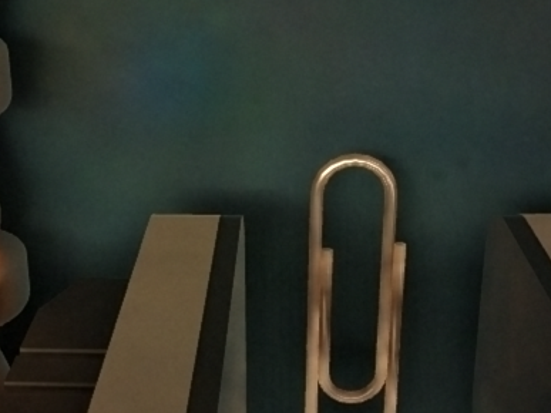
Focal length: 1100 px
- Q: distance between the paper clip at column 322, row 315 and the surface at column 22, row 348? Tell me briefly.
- approx 2.9 cm
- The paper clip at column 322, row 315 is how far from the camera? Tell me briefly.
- About 9.0 cm from the camera.
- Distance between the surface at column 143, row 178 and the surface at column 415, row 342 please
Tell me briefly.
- They're about 2.7 cm apart.
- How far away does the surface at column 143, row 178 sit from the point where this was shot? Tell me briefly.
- The surface at column 143, row 178 sits about 8.9 cm away.
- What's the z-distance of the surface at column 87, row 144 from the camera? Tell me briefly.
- Its depth is about 8.8 cm.
